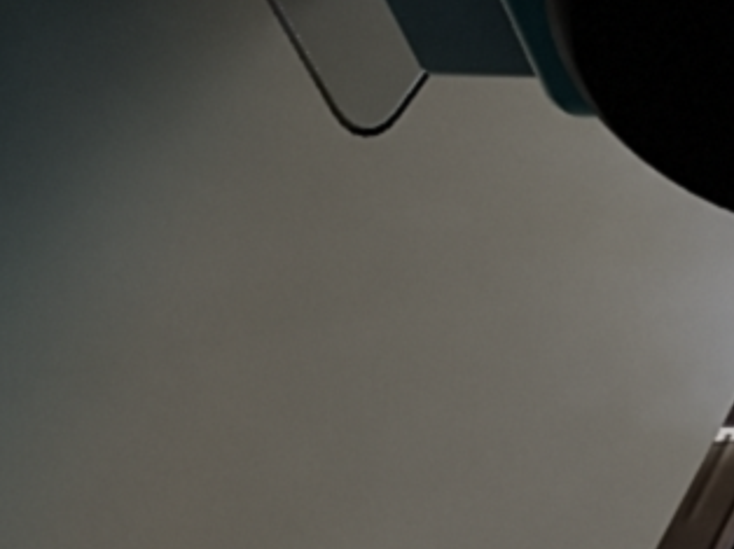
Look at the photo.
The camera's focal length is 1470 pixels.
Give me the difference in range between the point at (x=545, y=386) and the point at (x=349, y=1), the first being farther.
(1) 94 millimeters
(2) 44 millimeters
(1) 94 millimeters
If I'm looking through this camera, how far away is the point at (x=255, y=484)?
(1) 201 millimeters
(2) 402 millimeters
(2) 402 millimeters
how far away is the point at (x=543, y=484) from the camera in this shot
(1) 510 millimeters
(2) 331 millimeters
(1) 510 millimeters
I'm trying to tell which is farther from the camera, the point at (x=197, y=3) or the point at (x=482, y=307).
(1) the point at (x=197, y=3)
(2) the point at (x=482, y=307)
(2) the point at (x=482, y=307)
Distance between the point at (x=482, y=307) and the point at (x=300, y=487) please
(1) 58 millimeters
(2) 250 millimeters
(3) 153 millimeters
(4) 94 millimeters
(4) 94 millimeters
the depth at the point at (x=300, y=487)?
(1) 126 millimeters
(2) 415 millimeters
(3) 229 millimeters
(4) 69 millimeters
(2) 415 millimeters
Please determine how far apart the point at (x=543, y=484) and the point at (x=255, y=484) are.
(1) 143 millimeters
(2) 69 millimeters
(1) 143 millimeters
